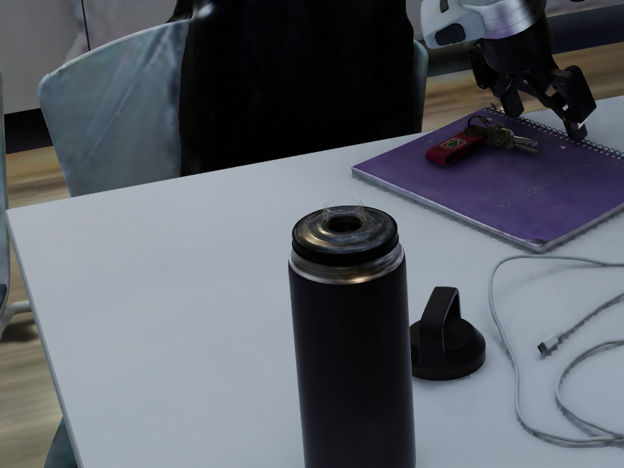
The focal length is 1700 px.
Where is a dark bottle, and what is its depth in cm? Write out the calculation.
Location: (336, 365)
Opposite edges: (295, 360), (410, 354)
Size in the image = sqrt((410 - 295)**2 + (360 - 354)**2) = 115 px
Physical size ~ 8.5 cm
Depth = focal length * physical size / size in the image = 1700 * 8.5 / 115 = 125.7 cm
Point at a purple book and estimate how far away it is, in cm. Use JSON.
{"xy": [570, 198], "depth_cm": 169.9}
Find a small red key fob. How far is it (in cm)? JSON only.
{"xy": [508, 140], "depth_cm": 180.4}
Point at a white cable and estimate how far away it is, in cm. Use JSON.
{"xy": [619, 436], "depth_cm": 133.1}
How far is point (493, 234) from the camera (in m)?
1.66
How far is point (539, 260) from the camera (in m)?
1.61
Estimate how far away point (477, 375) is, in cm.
143.6
